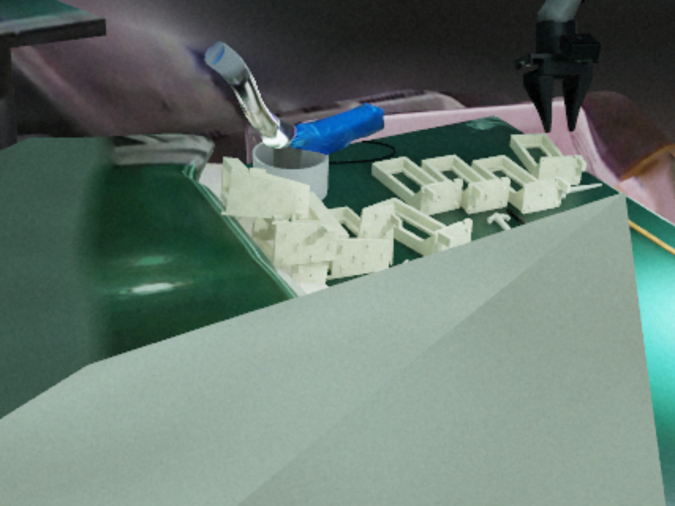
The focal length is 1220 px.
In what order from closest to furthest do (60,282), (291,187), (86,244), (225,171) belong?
(60,282) < (86,244) < (291,187) < (225,171)

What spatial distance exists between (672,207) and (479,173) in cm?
64.0

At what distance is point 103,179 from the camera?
1352 mm

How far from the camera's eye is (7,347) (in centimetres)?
103.2

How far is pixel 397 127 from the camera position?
2151 millimetres

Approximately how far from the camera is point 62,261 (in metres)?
1.190

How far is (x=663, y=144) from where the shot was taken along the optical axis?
2137 mm

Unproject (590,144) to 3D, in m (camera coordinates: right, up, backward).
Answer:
(0.479, 0.205, -2.293)

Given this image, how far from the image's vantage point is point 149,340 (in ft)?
3.469

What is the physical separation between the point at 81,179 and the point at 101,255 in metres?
0.170

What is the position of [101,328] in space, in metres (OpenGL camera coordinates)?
(-0.205, -0.066, -1.073)

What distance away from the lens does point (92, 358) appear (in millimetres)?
1028

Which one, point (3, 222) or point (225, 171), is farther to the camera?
point (225, 171)

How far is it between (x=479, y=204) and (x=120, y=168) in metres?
0.448

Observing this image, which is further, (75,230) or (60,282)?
(75,230)

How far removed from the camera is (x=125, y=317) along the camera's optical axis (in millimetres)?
1093

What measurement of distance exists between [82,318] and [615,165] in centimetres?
140.7
